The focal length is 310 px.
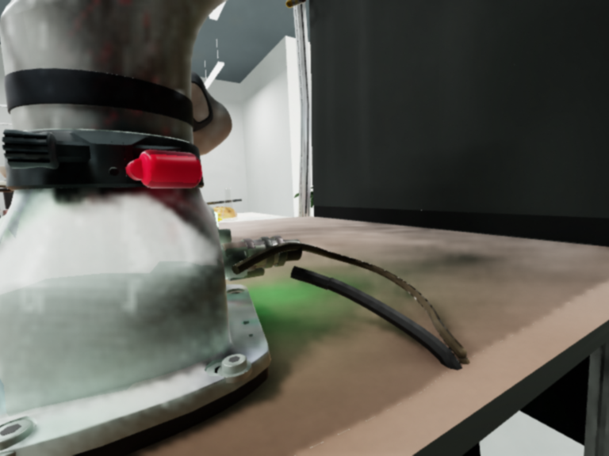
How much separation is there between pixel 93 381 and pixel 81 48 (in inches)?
7.38

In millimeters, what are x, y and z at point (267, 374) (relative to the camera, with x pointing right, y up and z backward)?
(-20, -86, -189)

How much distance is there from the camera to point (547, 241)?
21.86 inches

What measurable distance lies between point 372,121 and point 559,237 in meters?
0.650

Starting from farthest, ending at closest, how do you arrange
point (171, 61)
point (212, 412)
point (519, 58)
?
point (519, 58) > point (171, 61) > point (212, 412)

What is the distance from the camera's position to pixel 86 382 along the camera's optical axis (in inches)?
5.97

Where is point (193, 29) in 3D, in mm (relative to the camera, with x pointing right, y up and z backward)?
(-86, 157, -261)

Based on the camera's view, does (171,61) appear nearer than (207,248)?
No

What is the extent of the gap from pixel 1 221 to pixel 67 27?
129 millimetres

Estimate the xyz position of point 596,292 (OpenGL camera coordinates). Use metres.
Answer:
(0.291, -0.064, -0.278)

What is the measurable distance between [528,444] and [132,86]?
1348 millimetres

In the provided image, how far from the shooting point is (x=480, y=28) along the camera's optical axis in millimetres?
654

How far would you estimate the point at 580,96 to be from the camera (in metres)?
0.502

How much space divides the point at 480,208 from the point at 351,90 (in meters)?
0.672

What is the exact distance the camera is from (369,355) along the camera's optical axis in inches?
7.95

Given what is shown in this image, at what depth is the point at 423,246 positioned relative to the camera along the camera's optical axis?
0.569 metres

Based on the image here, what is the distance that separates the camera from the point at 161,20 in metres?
0.229

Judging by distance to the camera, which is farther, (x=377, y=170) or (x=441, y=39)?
(x=377, y=170)

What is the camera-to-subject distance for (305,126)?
139.9cm

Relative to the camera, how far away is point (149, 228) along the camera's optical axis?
0.618ft

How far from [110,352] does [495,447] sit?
4.032ft

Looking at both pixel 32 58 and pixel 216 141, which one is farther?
pixel 216 141

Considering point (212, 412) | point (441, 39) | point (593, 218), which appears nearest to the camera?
point (212, 412)
